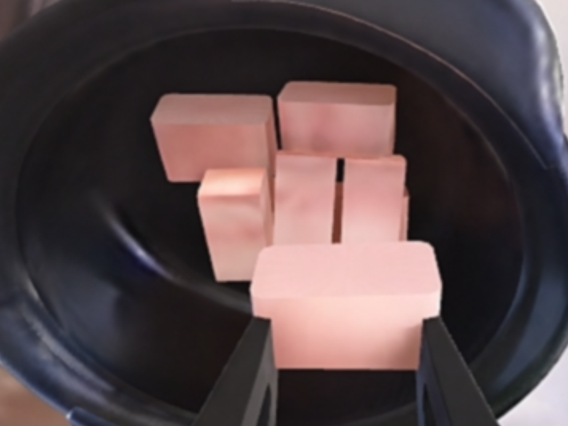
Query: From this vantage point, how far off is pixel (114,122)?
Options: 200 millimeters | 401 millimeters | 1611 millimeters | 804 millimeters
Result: 200 millimeters
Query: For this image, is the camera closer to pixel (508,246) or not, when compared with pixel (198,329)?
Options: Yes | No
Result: Yes
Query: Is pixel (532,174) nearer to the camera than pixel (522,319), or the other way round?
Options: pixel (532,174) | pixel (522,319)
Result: pixel (532,174)
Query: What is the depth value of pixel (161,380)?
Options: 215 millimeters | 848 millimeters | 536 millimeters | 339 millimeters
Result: 215 millimeters
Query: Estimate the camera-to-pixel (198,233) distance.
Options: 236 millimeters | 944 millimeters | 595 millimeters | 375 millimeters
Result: 236 millimeters
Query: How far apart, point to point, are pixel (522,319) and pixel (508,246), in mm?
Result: 24 millimeters
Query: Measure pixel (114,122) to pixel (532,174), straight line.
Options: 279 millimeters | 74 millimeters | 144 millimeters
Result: 144 millimeters
